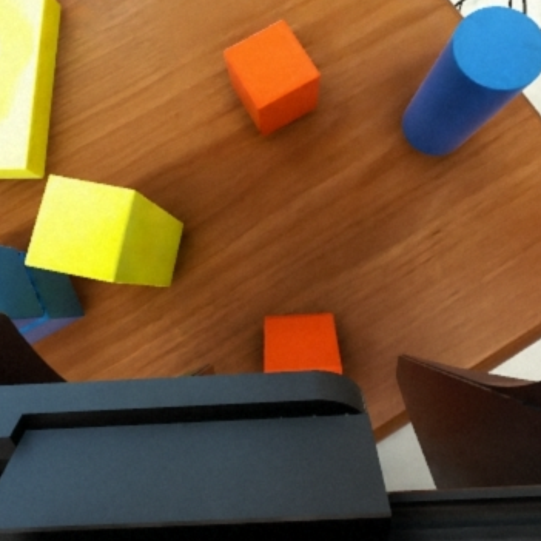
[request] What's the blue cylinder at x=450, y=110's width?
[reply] 29 mm
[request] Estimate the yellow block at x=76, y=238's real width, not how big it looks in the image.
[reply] 28 mm
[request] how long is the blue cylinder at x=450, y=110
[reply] 63 mm
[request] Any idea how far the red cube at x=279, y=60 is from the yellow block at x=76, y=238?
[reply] 102 mm
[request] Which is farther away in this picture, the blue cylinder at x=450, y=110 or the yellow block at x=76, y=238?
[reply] the blue cylinder
